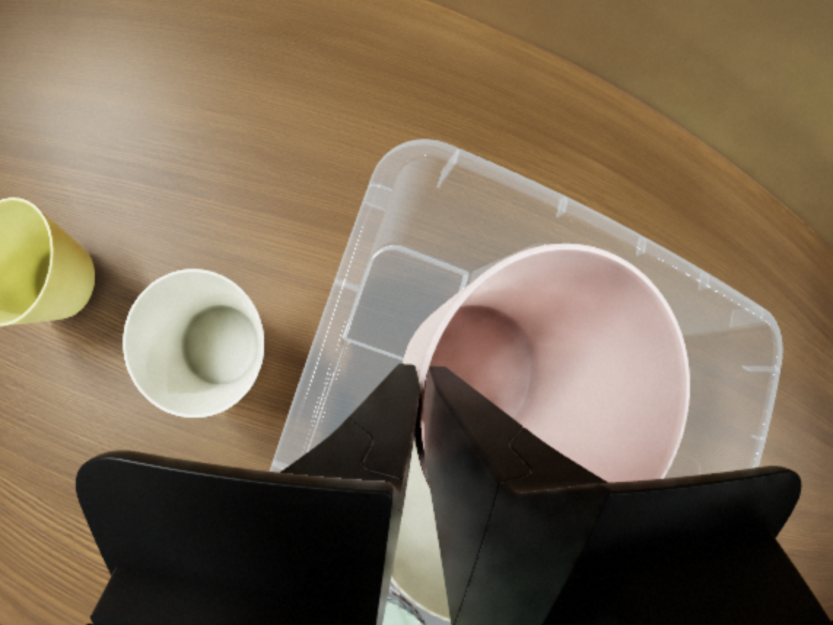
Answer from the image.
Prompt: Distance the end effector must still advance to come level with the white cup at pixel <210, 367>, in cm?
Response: 17.4 cm.

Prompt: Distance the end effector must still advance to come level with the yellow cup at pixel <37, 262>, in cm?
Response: 18.2 cm.

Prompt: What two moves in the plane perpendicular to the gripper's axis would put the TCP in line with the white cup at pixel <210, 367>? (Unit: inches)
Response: Left by 4.9 in, down by 3.7 in.

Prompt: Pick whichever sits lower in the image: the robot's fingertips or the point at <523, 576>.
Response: The point at <523, 576>.

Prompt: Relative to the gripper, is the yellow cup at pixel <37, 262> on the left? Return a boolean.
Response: True

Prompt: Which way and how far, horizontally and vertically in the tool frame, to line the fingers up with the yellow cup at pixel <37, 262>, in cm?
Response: Left by 26.5 cm, down by 1.9 cm.

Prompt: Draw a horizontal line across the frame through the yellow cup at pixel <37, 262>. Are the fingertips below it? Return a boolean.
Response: True.

